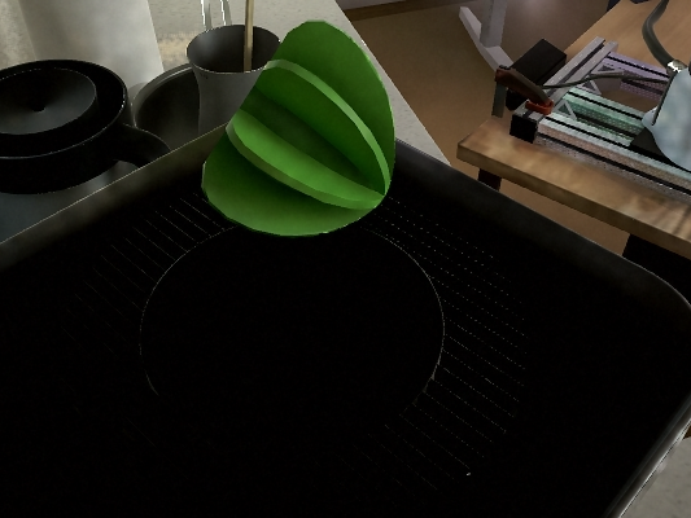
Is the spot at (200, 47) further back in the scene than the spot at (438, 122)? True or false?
False

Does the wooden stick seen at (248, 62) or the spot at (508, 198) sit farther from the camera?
wooden stick seen at (248, 62)

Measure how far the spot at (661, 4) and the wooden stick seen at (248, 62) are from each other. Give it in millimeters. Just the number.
1007

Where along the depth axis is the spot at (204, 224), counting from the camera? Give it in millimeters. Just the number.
223

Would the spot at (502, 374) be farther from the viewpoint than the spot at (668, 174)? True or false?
False

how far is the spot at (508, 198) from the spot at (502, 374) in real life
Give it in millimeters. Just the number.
69

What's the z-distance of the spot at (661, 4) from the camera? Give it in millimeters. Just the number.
1376

